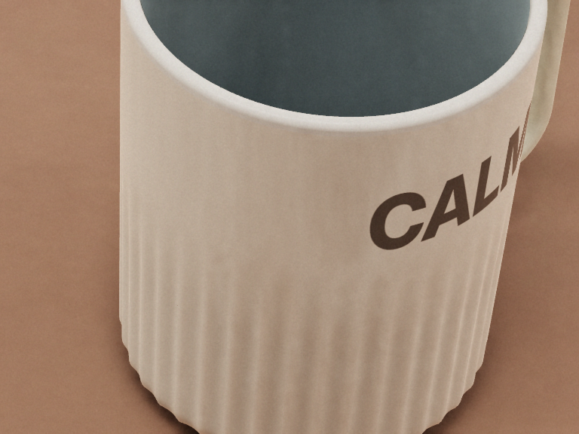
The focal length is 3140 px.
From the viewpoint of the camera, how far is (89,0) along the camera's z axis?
2.379 feet

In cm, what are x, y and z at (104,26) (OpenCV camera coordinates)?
(-4.2, -4.4, 71.9)

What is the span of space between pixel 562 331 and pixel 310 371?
0.078 metres

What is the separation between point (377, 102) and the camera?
64.7cm

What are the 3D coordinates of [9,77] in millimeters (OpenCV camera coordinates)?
(-63, -31, 704)

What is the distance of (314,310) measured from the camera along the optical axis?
1.928ft

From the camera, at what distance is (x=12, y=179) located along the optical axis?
680mm

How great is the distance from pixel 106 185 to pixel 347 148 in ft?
0.433

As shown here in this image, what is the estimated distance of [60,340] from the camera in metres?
0.645

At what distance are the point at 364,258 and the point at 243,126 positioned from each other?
3.8 cm

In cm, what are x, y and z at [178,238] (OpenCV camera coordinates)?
(-2.1, 0.4, 58.9)

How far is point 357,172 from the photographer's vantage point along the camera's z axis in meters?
0.563

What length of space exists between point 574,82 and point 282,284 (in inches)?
6.02

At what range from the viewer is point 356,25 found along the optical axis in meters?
0.635

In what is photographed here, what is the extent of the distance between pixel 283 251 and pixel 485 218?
0.041 meters

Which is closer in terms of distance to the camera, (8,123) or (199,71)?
(199,71)

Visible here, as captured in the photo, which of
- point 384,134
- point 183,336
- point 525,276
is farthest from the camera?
point 525,276

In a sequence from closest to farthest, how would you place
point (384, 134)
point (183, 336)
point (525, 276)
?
point (384, 134) < point (183, 336) < point (525, 276)

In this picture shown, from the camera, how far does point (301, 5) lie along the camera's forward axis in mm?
633

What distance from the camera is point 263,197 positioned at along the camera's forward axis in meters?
0.569

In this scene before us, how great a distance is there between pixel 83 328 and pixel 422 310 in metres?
0.086

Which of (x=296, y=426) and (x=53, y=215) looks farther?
(x=53, y=215)
